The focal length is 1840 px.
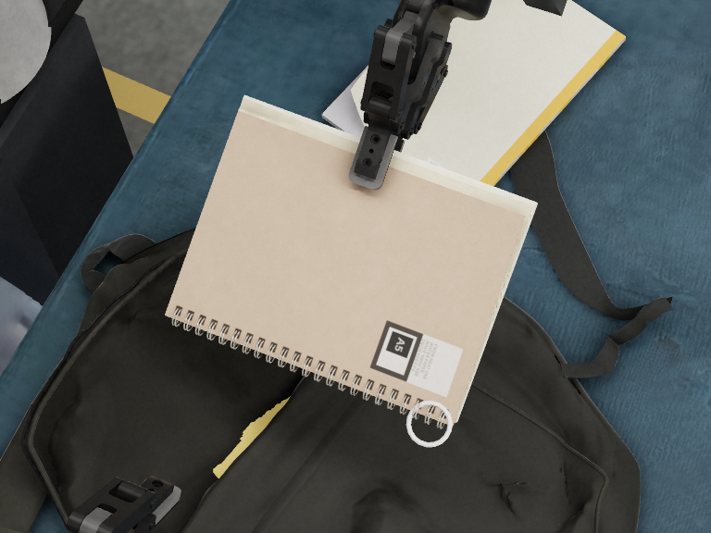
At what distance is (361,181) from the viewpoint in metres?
1.19

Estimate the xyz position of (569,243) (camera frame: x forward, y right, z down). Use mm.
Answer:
(1420, 165, -17)

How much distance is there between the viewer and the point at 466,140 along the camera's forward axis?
1456 mm

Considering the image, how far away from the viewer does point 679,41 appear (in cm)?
149.3

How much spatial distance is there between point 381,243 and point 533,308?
0.807 feet

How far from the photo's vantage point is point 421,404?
1178 mm

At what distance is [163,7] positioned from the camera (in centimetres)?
244.2

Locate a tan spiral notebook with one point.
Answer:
(420, 291)

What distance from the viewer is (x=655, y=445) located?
135.4 cm

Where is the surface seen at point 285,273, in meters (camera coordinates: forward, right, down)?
(1.206, -0.046, 0.005)

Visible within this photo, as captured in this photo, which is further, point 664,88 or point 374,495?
point 664,88

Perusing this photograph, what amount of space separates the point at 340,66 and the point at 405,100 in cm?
33.1

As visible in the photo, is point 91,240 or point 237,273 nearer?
point 237,273

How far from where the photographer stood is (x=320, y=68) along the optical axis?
59.05 inches

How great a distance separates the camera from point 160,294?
1.32 m

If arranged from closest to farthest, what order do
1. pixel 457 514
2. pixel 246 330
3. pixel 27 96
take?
pixel 246 330, pixel 457 514, pixel 27 96

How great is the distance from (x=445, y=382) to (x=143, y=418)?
25.6 centimetres

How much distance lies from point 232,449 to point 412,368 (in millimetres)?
212
